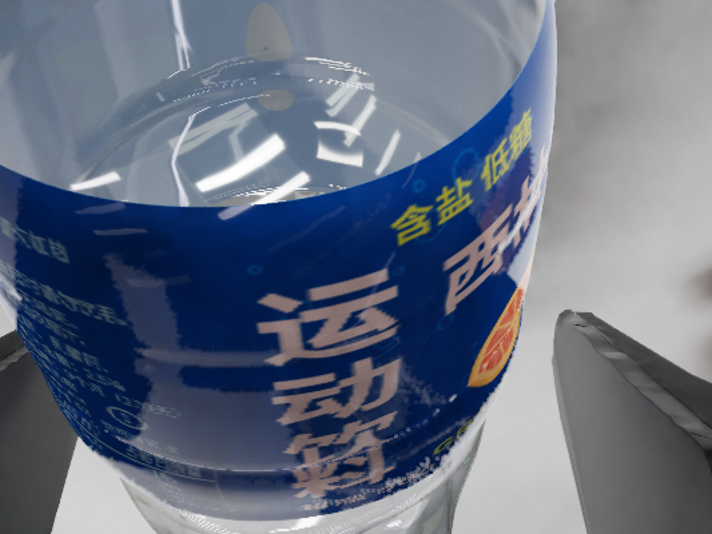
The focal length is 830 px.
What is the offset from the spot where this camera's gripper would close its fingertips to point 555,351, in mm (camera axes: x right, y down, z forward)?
(41, 9, 4)

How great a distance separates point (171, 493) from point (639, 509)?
0.197 ft

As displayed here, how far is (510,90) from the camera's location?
2.62 inches

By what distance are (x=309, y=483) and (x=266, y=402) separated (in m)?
0.02

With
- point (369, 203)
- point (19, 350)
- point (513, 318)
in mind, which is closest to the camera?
point (369, 203)

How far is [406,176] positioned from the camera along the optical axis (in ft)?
0.20

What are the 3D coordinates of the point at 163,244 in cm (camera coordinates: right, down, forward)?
(-1.4, -0.2, 6.2)

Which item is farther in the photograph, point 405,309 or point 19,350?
point 19,350

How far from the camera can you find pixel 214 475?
0.10 metres

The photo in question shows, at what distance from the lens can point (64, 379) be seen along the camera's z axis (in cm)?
8.6

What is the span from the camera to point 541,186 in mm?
86

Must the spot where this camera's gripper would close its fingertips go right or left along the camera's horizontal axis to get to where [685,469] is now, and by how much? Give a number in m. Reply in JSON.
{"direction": "right", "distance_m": 0.043}

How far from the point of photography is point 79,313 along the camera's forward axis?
71 mm

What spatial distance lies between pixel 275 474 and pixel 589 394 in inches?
2.21

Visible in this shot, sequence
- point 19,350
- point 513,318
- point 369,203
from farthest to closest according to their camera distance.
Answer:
1. point 19,350
2. point 513,318
3. point 369,203

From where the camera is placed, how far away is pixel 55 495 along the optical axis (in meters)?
0.14

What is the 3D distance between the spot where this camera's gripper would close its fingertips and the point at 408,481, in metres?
0.04

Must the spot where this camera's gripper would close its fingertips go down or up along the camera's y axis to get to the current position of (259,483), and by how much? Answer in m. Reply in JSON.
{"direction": "down", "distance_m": 0.019}

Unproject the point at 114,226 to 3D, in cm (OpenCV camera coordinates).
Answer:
(-1.8, -0.3, 6.2)

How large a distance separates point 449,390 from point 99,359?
3.8 centimetres

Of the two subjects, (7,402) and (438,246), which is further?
(7,402)

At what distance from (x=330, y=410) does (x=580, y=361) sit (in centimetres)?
6.4

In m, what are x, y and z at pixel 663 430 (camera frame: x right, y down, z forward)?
(0.036, 0.019, 0.098)

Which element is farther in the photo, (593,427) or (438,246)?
(593,427)

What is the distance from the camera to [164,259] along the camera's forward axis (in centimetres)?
6.3

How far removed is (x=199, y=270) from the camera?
6.3 cm
